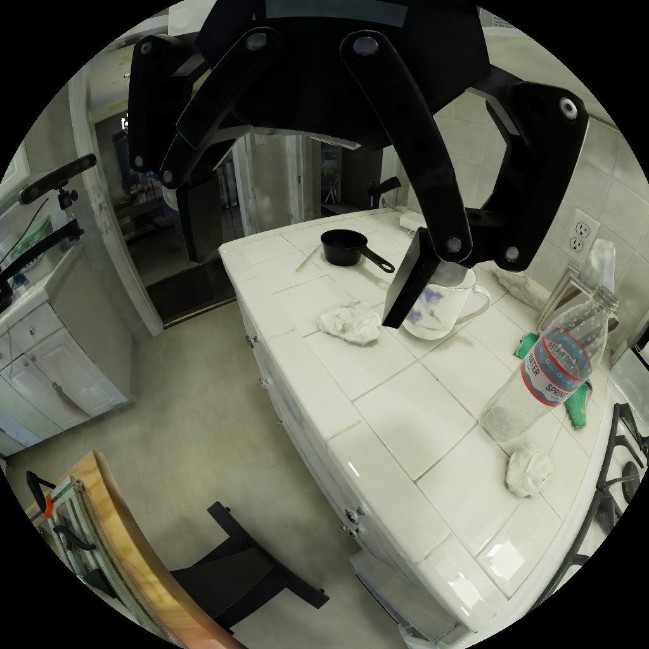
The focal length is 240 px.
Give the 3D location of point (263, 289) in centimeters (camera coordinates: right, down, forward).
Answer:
(-10.3, -5.8, 40.1)

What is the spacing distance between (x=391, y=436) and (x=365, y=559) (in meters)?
0.708

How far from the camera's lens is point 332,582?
1.928 ft

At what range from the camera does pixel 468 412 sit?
23.9 centimetres

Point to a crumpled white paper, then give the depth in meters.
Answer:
(535, 464), 0.154 meters

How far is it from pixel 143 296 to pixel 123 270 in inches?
9.42

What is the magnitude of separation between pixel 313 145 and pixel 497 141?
3.834 ft

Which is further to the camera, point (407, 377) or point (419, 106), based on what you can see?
point (407, 377)

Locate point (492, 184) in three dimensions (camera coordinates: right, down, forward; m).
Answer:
(0.432, -0.359, 0.448)

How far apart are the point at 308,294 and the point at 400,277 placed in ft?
1.009

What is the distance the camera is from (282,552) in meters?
0.687

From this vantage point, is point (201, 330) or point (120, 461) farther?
point (201, 330)

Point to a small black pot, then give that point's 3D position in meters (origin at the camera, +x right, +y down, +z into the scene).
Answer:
[341, 242], at (0.037, -0.172, 0.492)

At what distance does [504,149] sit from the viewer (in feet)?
1.204

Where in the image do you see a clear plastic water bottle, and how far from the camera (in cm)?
(547, 375), 13.1 cm

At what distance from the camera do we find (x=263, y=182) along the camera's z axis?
132.0 centimetres

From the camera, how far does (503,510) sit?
0.149 metres

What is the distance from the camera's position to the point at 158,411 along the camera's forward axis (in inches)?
44.54

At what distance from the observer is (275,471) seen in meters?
0.962

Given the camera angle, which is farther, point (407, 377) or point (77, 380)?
point (77, 380)
